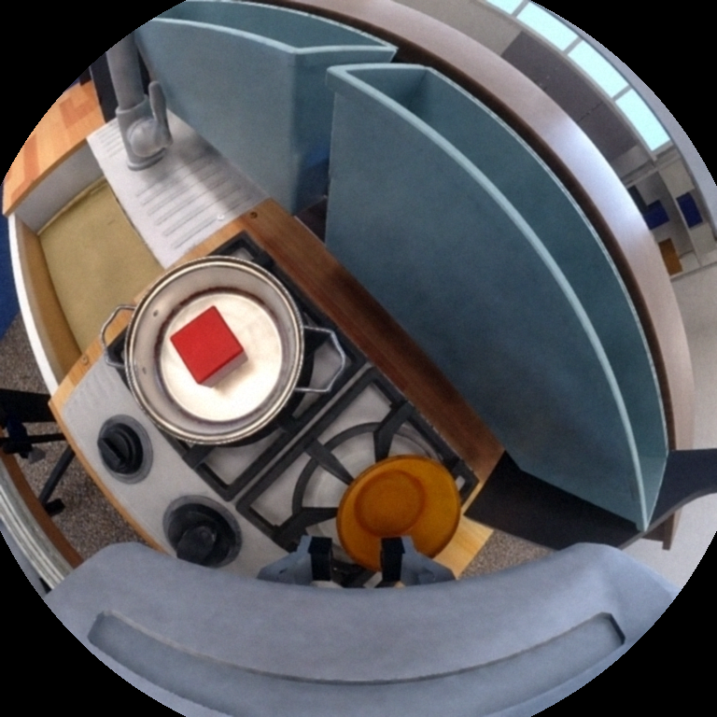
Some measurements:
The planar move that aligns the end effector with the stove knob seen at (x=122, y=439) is 0.149 metres left and 0.044 metres up.
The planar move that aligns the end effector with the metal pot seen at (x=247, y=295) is 0.068 metres left and 0.136 metres up.
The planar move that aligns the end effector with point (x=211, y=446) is 0.085 metres left and 0.044 metres up.
